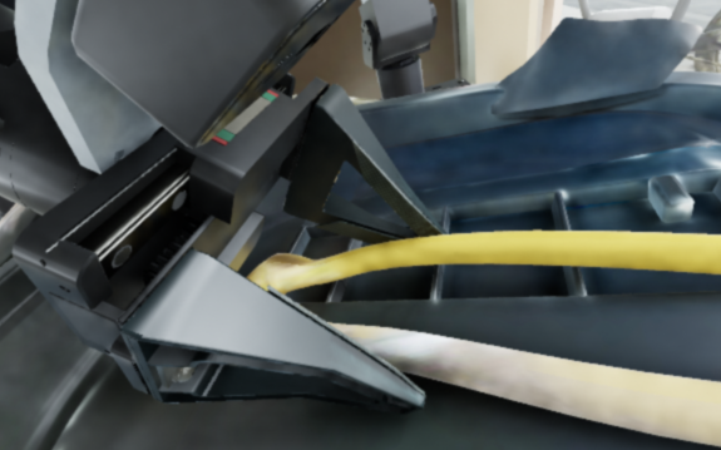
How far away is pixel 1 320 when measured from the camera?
0.17 meters

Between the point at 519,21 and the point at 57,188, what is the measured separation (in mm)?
1590

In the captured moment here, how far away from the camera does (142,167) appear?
0.08 metres

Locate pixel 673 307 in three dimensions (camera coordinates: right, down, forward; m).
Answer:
(0.093, 0.024, 0.097)

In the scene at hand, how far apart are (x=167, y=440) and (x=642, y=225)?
8.40 inches

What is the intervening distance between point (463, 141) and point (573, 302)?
10.8 cm

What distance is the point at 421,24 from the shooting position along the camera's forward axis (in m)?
0.38

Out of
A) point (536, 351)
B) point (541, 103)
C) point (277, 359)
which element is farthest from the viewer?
point (541, 103)

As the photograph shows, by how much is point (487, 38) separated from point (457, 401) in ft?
5.96

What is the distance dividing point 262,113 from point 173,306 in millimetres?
66

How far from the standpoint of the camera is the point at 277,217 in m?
0.24

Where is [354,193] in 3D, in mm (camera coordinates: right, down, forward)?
(-4, -22, 224)

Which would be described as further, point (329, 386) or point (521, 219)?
point (521, 219)

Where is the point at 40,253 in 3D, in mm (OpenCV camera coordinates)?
(-61, 5, 65)

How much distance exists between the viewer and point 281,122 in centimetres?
10.7

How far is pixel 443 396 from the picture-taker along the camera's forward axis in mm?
108

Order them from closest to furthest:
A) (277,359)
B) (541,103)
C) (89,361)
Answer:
(277,359), (541,103), (89,361)

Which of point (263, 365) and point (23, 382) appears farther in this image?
point (23, 382)

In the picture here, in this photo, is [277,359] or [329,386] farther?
[329,386]

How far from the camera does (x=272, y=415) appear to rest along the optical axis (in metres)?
0.13

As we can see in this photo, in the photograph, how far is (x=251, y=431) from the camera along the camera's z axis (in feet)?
0.42

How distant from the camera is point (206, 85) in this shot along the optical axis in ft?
0.16

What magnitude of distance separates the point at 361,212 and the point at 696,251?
0.12 meters
